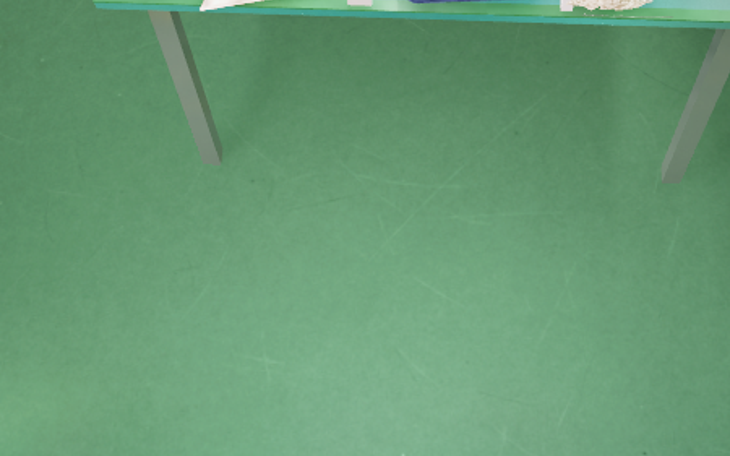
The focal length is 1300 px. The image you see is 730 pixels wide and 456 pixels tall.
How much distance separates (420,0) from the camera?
2.149 meters

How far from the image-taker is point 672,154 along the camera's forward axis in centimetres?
273.7

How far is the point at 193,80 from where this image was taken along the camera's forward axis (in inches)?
101.07

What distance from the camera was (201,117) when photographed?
270.5cm

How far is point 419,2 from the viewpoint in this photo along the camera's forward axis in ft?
7.050

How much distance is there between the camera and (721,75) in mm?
2409

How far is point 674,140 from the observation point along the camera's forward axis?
8.940ft

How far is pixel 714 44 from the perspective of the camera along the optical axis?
2347mm

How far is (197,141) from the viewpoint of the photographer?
9.237 ft
